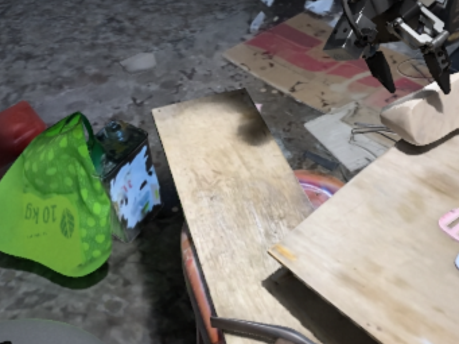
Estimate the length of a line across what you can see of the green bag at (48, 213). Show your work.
Physical span ~ 33.6 cm
Edge pixels: (45, 129), (51, 268)
Span in pixels = sqrt((51 - 45)**2 + (268 - 129)**2) = 139 px
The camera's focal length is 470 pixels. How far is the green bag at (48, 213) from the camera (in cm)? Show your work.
Distance = focal length * physical span / span in pixels = 470 * 33.6 / 139 = 113.6 cm
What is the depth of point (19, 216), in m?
1.16
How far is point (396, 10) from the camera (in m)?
0.52
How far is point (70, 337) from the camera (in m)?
0.79
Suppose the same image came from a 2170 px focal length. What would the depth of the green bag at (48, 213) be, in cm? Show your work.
Distance = focal length * physical span / span in pixels = 2170 * 33.6 / 139 = 524.5 cm
